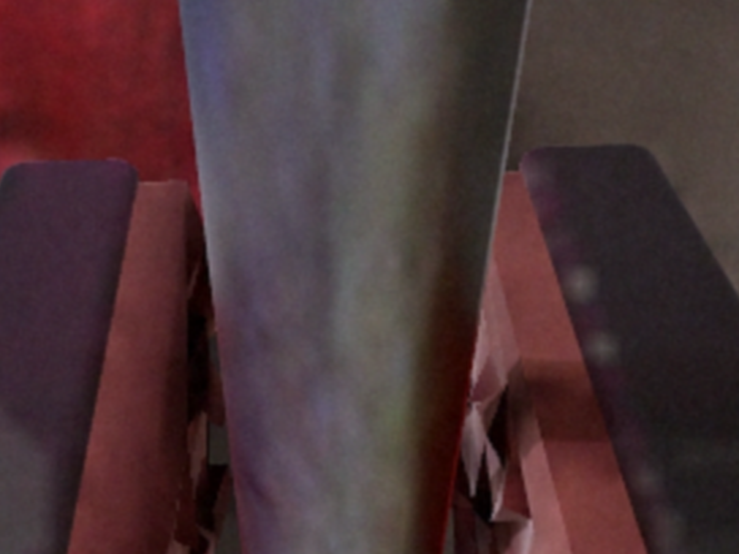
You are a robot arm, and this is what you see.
**Let me know the depth of point (x=316, y=33). Roughly is fine.**
4 centimeters.

**Let me know the depth of point (x=680, y=224). Roughly is fine.**
7 centimeters.

**Let me know the depth of point (x=36, y=234). Roughly is fine.**
7 centimeters.

**Let me know the depth of point (x=683, y=473). Roughly is fine.**
5 centimeters.

